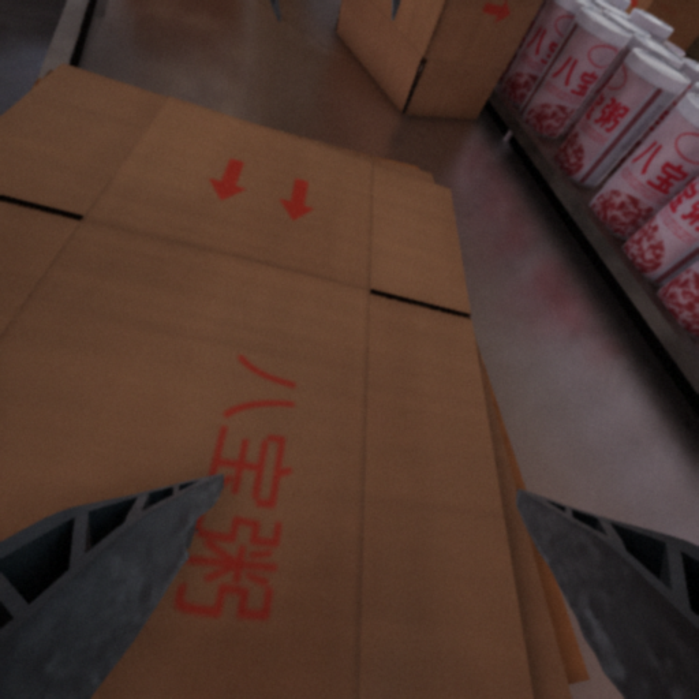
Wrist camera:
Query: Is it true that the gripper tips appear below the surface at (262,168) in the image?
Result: yes
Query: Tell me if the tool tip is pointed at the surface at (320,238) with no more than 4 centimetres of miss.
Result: no
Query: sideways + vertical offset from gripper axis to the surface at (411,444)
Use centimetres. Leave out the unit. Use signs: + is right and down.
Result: 1.8, 1.1
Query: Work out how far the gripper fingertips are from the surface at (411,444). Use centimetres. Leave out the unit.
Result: 6.3
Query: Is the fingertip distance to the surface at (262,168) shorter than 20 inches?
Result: yes
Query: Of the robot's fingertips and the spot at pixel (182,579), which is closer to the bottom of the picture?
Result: the spot at pixel (182,579)
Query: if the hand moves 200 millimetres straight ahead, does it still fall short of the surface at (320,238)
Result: no
